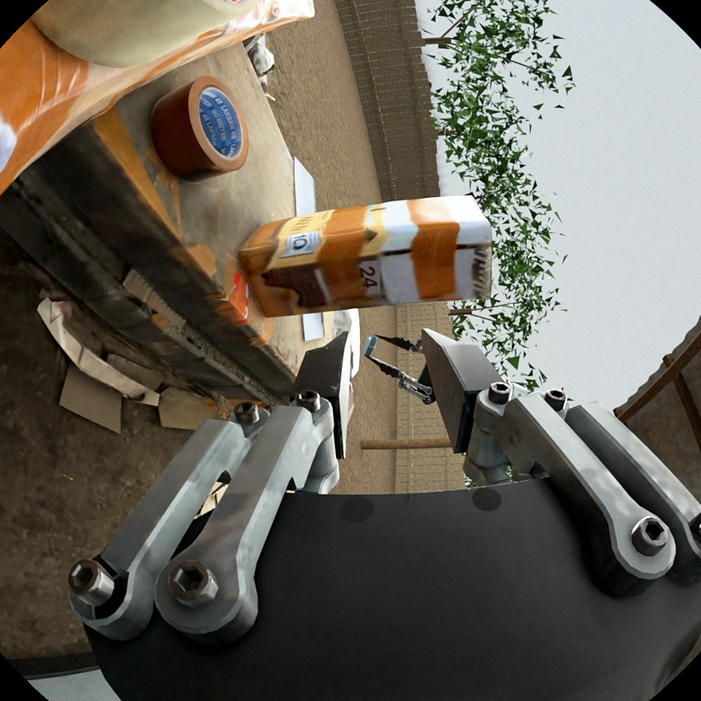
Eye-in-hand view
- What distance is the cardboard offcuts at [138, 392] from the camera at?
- 42.0 cm
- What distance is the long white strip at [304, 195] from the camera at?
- 57.4 cm
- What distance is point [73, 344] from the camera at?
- 30.7 cm
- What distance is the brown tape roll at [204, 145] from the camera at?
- 20.8 cm
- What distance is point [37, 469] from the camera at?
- 25.5 cm
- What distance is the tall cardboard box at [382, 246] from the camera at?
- 31.9 cm
